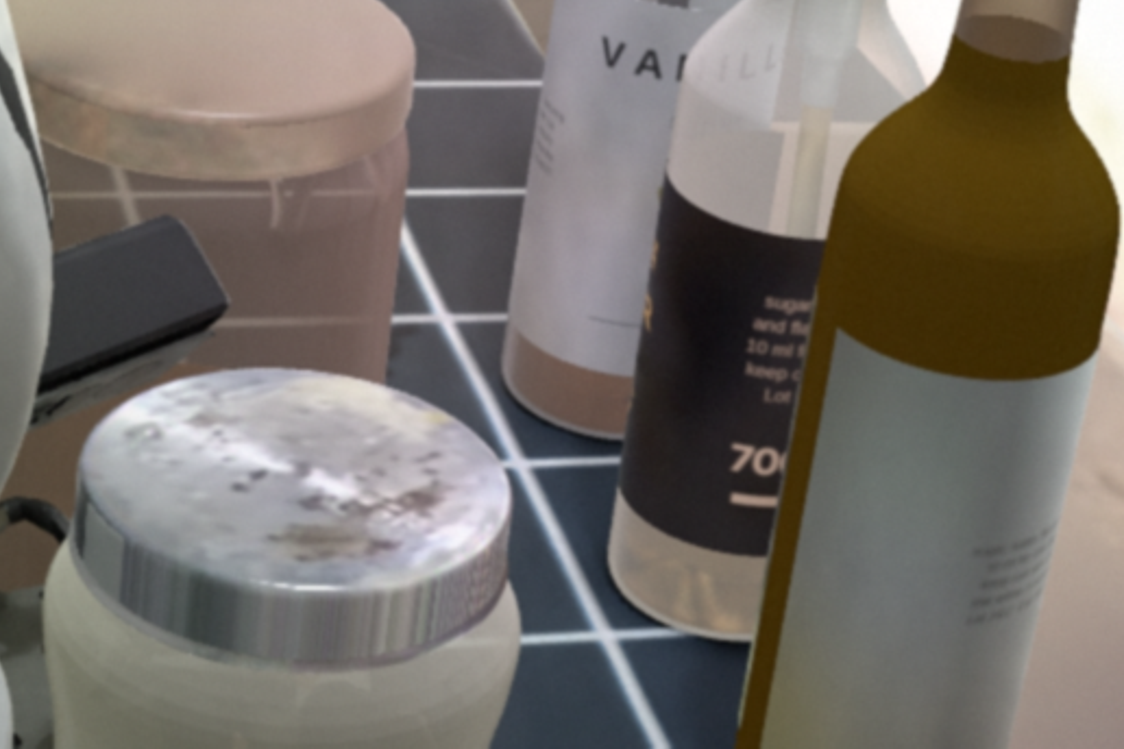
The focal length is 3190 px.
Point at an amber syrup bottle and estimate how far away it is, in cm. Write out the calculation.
Position in the image: (902, 532)
Endpoints: (808, 331), (1090, 386)
Size in the image = √((1090 - 808)² + (386 - 331)²) = 287 px
Real size ≈ 7.2 cm
Depth = focal length · real size / size in the image = 3190 · 7.2 / 287 = 80.0 cm
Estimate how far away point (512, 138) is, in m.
1.270
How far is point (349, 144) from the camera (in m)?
0.774
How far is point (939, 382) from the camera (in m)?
0.786
